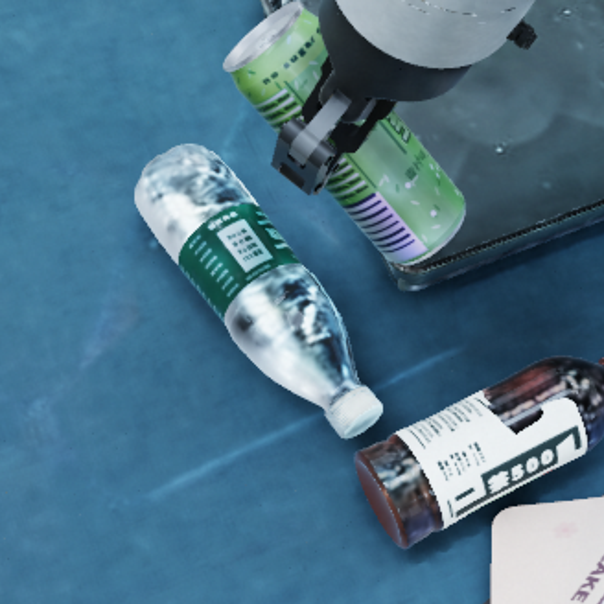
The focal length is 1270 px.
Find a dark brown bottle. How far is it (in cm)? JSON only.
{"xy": [394, 472], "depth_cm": 75.7}
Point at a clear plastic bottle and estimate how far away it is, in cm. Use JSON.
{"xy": [260, 288], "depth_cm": 79.8}
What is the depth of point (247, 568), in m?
0.79
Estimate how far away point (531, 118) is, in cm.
95.0
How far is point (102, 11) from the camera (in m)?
0.95
